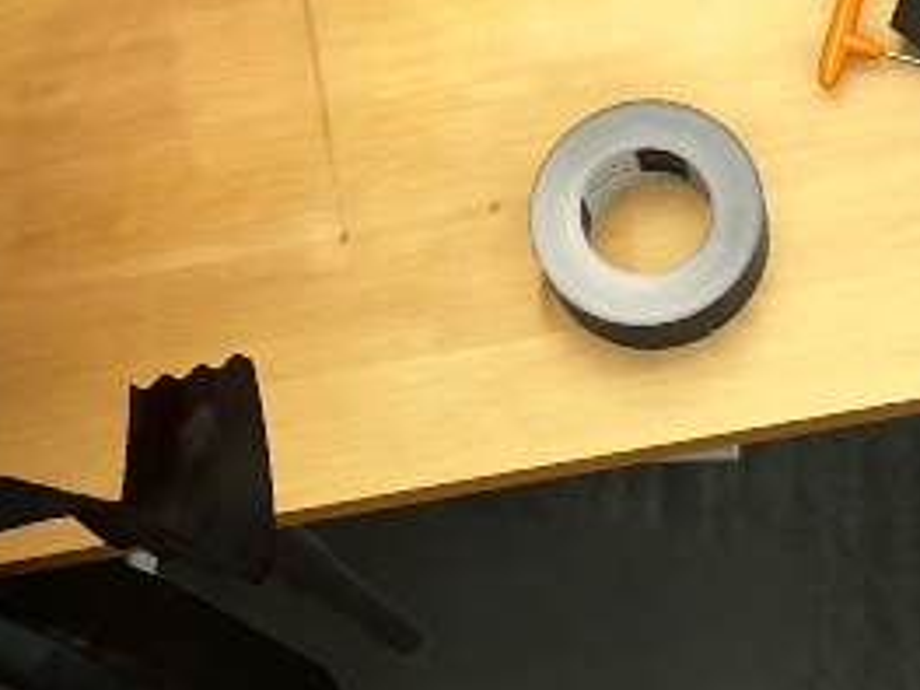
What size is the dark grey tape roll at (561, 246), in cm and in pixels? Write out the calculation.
Physical size ≈ 13.3 cm
Edge pixels: (596, 112), (708, 336)
Size in the image = sqrt((708 - 596)^2 + (336 - 112)^2) = 250 px
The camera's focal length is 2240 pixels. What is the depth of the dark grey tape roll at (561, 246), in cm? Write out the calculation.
Distance from the camera = focal length * physical size / size in the image = 2240 * 13.3 / 250 = 119.2 cm
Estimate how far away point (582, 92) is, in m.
1.248
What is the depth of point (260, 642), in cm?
177.7
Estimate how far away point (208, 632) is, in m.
1.639
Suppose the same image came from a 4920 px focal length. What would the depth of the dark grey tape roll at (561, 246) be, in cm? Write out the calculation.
Distance from the camera = focal length * physical size / size in the image = 4920 * 13.3 / 250 = 261.7 cm
